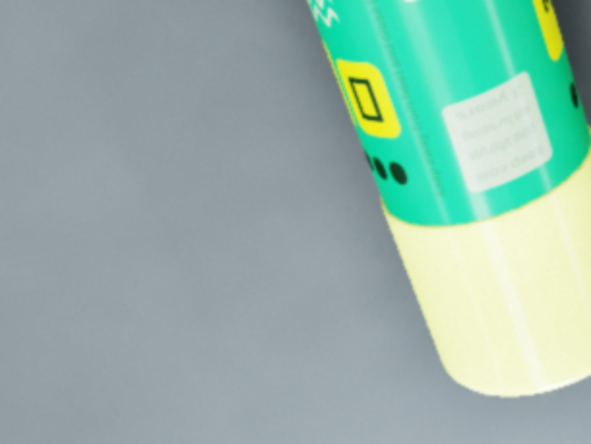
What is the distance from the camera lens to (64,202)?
237 mm

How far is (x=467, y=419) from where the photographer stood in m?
0.257

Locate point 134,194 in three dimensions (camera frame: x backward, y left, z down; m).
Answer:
(-0.237, 0.024, -0.004)

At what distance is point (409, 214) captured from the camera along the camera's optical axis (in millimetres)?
210

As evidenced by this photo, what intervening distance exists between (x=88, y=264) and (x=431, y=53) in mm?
74

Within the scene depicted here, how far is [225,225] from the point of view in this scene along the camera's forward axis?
9.42 inches

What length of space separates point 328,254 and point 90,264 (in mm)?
37

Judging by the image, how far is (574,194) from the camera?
0.207 metres

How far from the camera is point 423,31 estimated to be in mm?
193

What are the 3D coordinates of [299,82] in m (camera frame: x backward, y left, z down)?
(-0.229, -0.001, -0.020)

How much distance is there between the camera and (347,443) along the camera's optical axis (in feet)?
0.848

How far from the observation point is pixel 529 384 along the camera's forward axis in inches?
8.51
